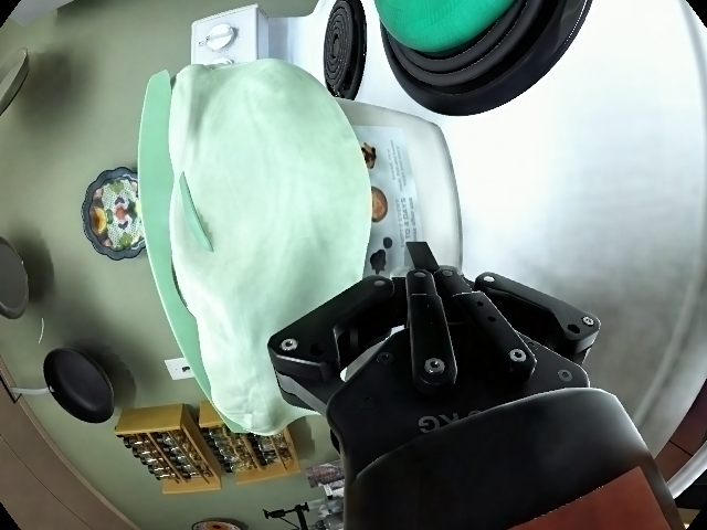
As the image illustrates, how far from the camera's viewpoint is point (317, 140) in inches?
5.62

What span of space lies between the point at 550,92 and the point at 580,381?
0.139 m

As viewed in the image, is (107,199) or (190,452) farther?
(190,452)

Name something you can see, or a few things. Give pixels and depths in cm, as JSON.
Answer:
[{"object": "hanging frying pan", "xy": [88, 391], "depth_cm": 55.9}, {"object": "large coil stove burner", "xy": [504, 49], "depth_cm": 11.8}]

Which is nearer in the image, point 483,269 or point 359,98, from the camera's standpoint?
point 483,269

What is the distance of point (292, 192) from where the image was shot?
14.2cm

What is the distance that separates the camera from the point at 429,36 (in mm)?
152

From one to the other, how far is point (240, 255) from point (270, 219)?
0.077ft

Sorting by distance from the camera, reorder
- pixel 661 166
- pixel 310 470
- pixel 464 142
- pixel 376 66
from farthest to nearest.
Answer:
pixel 310 470, pixel 376 66, pixel 464 142, pixel 661 166

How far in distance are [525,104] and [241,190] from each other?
164mm

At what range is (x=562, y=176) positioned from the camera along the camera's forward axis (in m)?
0.121

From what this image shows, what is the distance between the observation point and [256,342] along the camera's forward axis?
137 millimetres

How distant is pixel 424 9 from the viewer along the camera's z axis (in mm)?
138

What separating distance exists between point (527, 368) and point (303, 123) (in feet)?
0.479

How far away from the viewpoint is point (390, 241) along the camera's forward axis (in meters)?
0.185

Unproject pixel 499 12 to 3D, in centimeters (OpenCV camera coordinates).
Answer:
(8.1, -13.9, 10.4)

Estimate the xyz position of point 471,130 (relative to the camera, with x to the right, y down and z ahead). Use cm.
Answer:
(8.2, -9.3, 17.8)

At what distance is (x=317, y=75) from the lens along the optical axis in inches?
18.46
